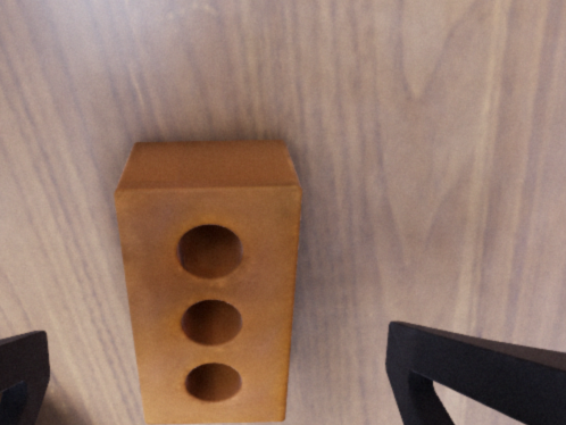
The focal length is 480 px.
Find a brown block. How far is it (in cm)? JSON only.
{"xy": [200, 247], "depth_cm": 16.6}
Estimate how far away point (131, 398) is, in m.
0.232
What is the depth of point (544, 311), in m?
0.209
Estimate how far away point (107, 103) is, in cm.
16.3
